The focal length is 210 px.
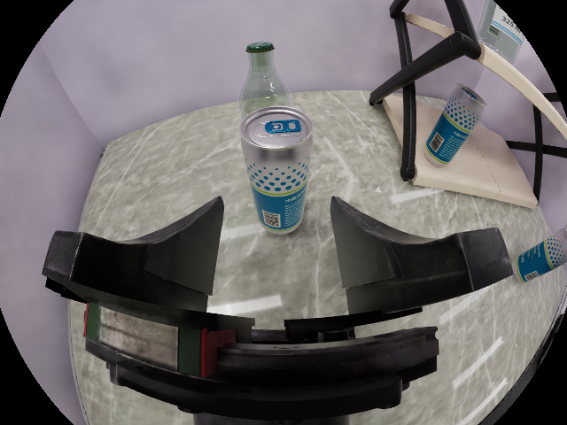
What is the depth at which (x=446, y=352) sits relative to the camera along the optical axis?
0.502ft

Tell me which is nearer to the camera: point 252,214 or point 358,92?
point 252,214

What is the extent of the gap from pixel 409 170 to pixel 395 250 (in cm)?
25.8

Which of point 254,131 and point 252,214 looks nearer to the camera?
point 254,131

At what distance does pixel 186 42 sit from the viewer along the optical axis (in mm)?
253

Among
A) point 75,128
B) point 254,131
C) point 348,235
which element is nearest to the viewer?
point 348,235

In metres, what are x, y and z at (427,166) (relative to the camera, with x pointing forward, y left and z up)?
(0.260, -0.223, 0.071)

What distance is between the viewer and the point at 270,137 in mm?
131

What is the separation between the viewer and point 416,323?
7.04 inches

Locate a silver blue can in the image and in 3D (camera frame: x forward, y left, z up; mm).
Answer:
(450,134), at (205, -232, 109)

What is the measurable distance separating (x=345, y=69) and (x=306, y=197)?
0.339m

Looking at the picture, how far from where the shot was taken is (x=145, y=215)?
255mm

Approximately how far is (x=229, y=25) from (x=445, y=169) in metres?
0.444

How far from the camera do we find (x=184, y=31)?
0.232 m

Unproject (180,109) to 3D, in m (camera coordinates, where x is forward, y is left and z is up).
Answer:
(0.370, 0.224, 0.224)

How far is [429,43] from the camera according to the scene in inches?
11.78

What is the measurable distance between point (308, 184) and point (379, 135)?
186mm

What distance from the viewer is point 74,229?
25.4 cm
